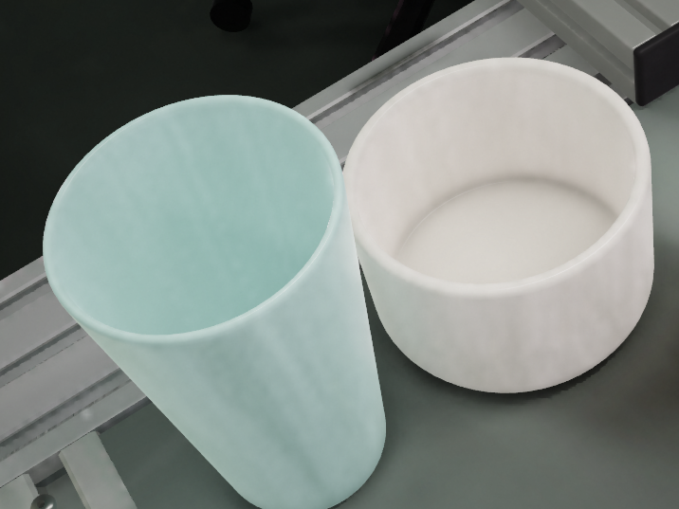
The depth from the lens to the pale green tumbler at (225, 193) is thirty-nine centimetres.
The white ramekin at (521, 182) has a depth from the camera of forty-eight centimetres.
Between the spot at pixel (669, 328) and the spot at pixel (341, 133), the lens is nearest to the spot at pixel (669, 328).
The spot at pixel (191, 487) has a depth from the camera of forty-four centimetres.
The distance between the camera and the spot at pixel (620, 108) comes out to forty-one centimetres.
